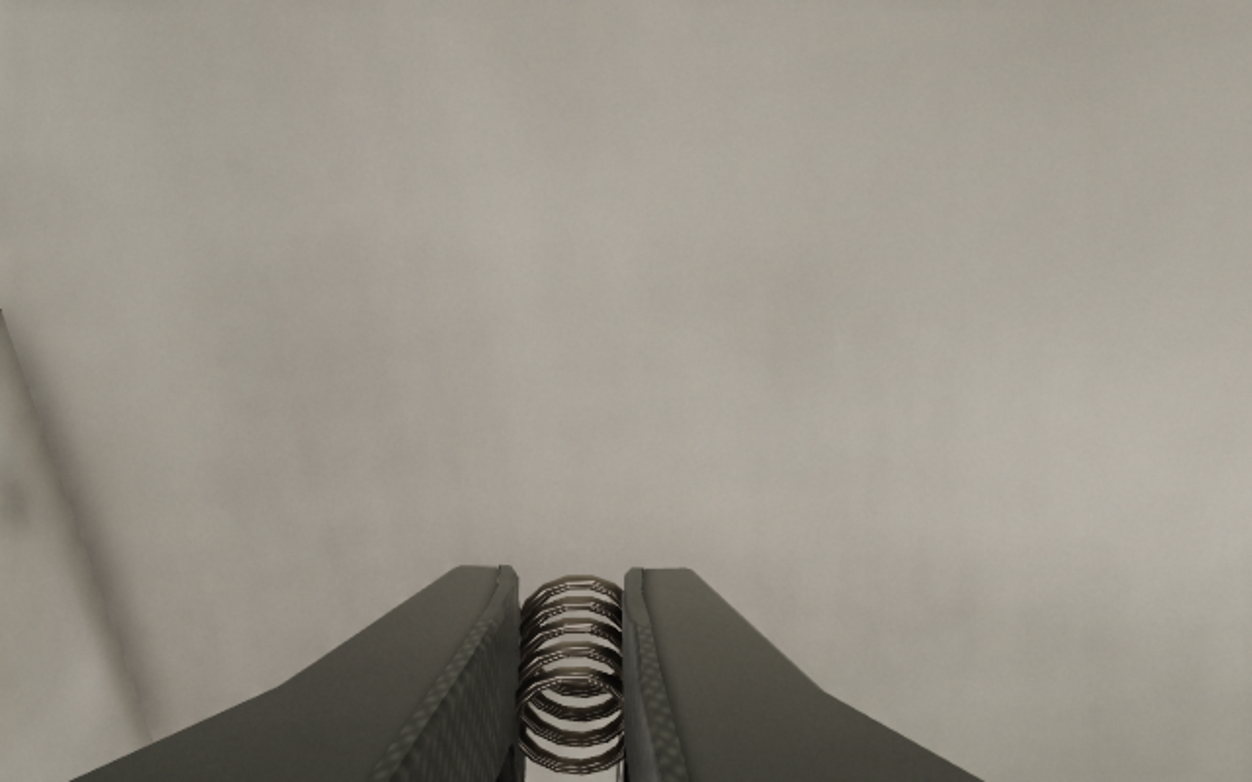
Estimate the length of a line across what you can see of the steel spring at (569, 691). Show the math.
True span ≈ 1.5 cm
Edge pixels: (569, 575), (569, 774)
Span in the image = 774 - 575 = 199 px
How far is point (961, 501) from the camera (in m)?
0.13
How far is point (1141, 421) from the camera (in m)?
0.12
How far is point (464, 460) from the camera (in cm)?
12.7
